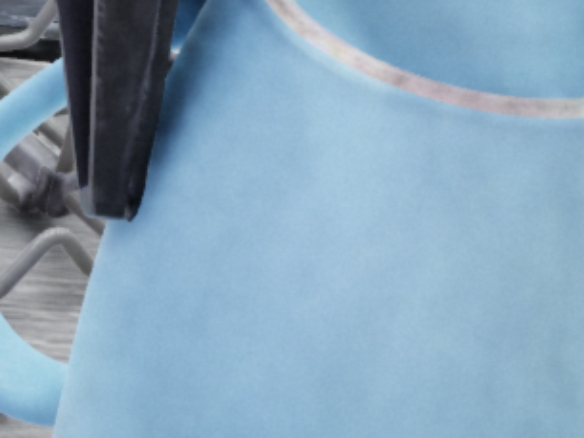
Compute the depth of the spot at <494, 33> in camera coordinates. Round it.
About 33 cm.
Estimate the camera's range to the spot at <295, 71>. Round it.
About 31 cm.
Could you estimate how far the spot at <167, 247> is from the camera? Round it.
About 33 cm.
